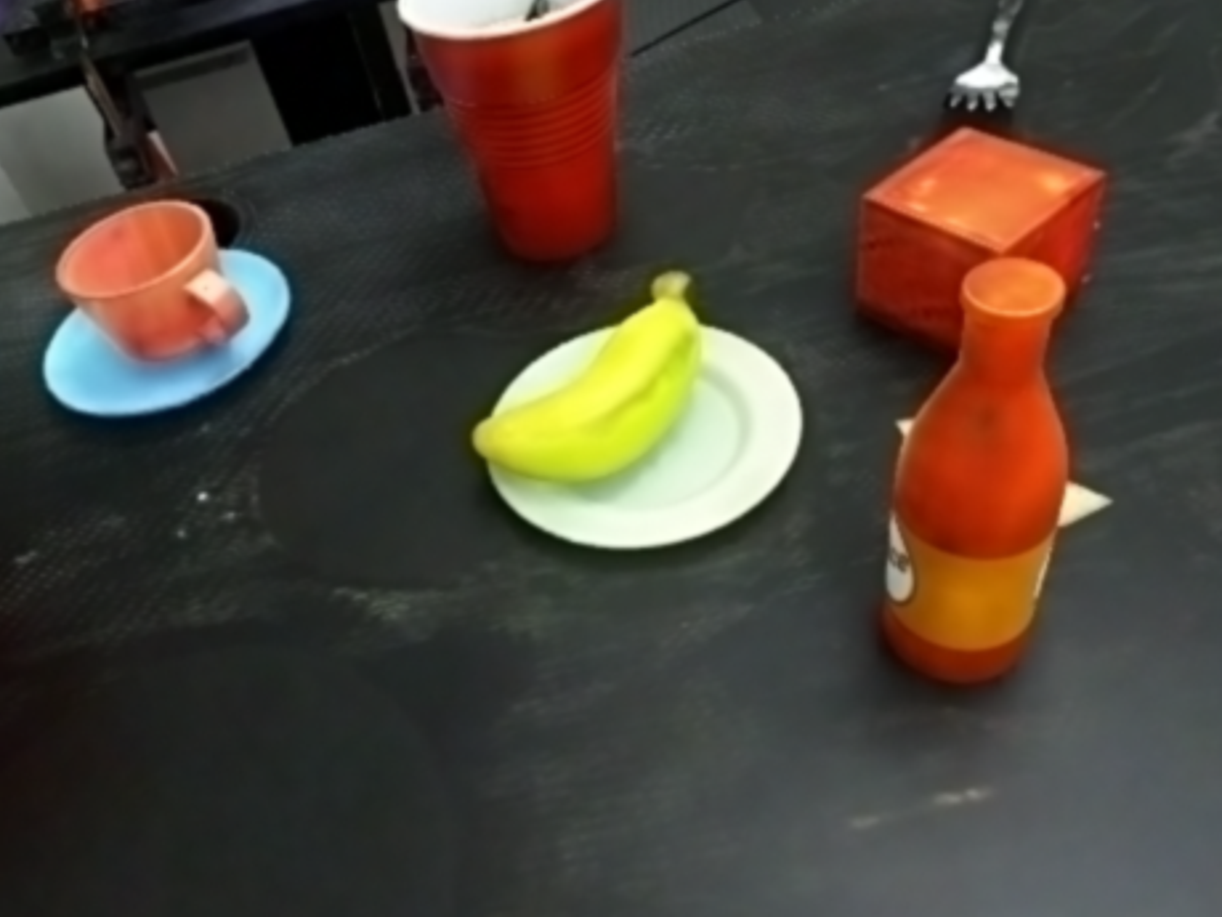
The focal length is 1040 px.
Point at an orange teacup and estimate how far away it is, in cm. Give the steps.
Position in the image: (171, 306)
Endpoints: (85, 315), (220, 257)
Apparent span = √((220 - 85)² + (315 - 257)²) = 147 px
Real span ≈ 5.3 cm
Depth = focal length × real span / apparent span = 1040 × 5.3 / 147 = 37.5 cm
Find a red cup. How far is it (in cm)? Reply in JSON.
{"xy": [559, 190], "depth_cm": 37.8}
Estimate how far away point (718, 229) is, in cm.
39.7
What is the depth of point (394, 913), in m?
0.24
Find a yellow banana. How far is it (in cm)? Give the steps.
Position in the image: (569, 434)
Endpoints: (518, 474), (698, 326)
Apparent span = √((698 - 518)² + (474 - 326)²) = 233 px
Real span ≈ 7.2 cm
Depth = focal length × real span / apparent span = 1040 × 7.2 / 233 = 32.1 cm
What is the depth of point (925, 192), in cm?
31.2
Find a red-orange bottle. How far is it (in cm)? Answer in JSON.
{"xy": [957, 516], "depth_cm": 21.0}
